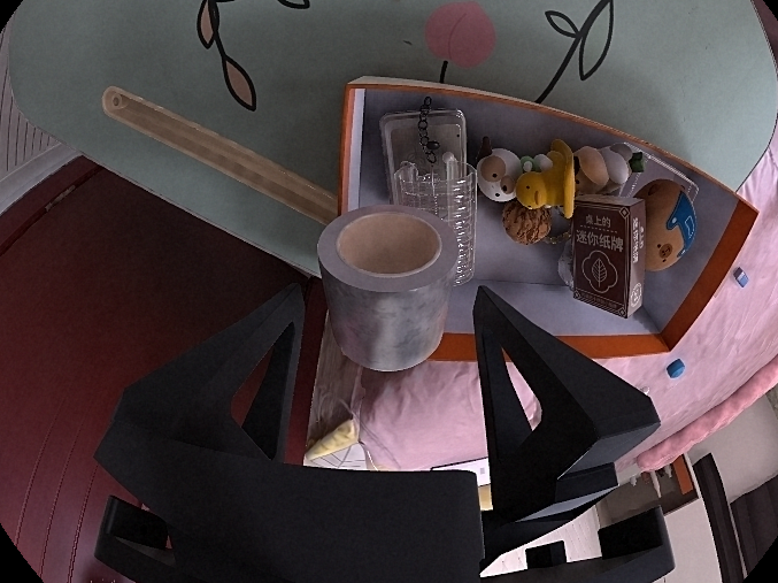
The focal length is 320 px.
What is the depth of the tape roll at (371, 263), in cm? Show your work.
Actual span ~ 6.0 cm
Edge pixels: (388, 204), (388, 371)
Apparent span = 371 - 204 = 167 px
Distance = focal length * actual span / apparent span = 320 * 6.0 / 167 = 11.5 cm
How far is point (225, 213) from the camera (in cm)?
18.7
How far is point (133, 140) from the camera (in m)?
0.147
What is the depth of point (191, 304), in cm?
59.0
